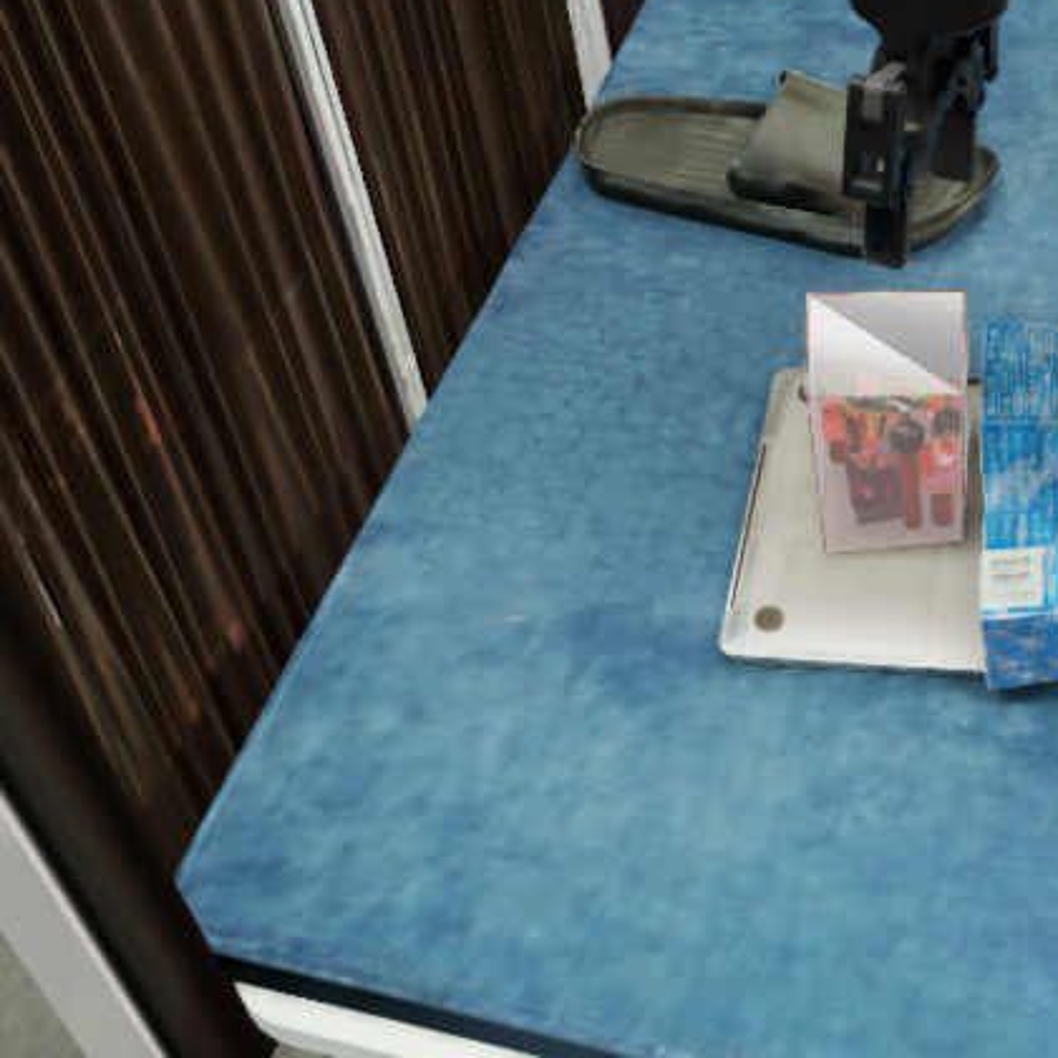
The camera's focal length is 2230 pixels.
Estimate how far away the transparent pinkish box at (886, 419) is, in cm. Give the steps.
Physical size ≈ 13.7 cm
Edges: (886, 292), (886, 548)
Size in pixels = 548 - 292 = 256 px
Depth = focal length * physical size / size in pixels = 2230 * 13.7 / 256 = 119.3 cm
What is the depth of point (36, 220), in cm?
127.7
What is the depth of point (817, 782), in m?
1.112
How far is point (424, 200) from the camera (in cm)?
167.8
